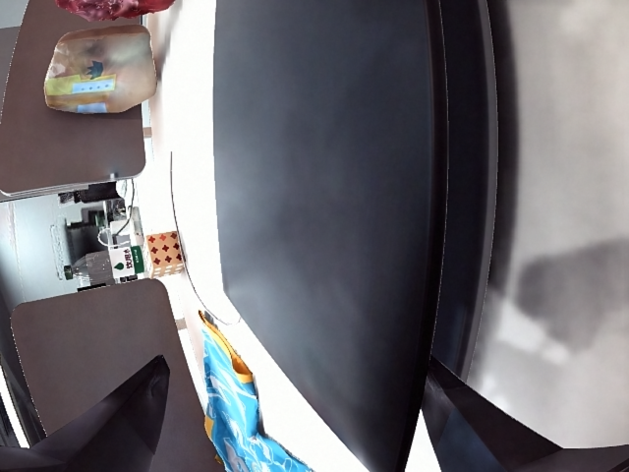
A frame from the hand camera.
In this image, the depth of the spot at pixel (140,324) is roughly fifty-three centimetres.
In this image, the depth of the blue jersey near (227,425) is roughly fifty centimetres.
In this image, the depth of the plastic bottle near (88,266) is roughly fifty-five centimetres.
In this image, the depth of the wooden cube near (160,251) is roughly forty-eight centimetres.
In this image, the depth of the spot at pixel (344,470) is roughly twenty-four centimetres.
In this image, the depth of the spot at pixel (18,145) is roughly forty-three centimetres.
